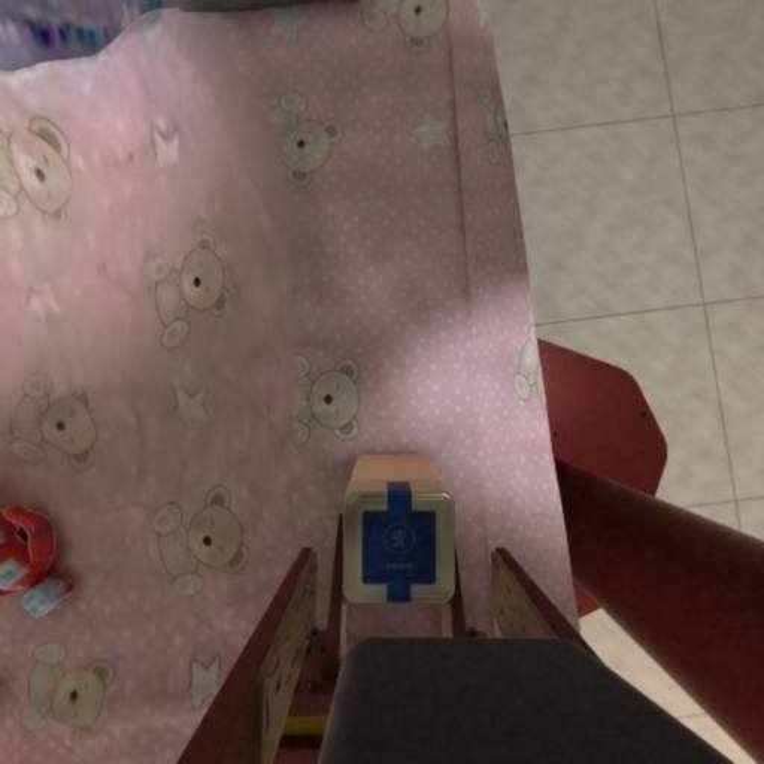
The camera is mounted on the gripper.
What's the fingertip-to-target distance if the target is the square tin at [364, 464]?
about 56 mm

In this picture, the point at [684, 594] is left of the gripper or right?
right

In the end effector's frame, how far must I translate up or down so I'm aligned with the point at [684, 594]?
down by 75 mm

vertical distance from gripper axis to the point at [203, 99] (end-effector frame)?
up by 265 mm

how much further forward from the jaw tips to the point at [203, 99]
about 67 mm

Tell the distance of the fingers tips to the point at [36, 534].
about 235 mm

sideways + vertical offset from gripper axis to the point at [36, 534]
left by 225 mm / down by 22 mm

